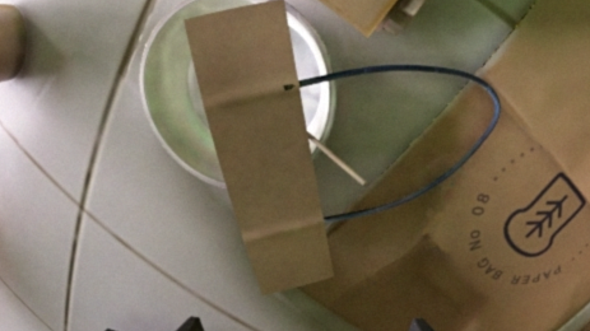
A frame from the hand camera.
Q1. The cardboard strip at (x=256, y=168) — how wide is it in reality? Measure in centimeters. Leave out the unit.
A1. 4.4

